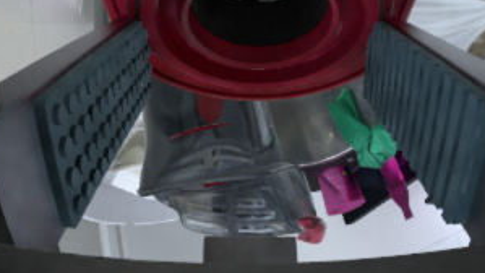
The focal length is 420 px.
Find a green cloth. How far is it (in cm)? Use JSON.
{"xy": [352, 129], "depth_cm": 83.1}
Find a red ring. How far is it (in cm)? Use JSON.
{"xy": [248, 2], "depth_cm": 13.2}
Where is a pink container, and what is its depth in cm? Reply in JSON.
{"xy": [344, 186], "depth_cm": 90.9}
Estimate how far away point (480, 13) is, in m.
0.206
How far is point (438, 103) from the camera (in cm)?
6.7
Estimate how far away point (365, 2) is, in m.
0.097
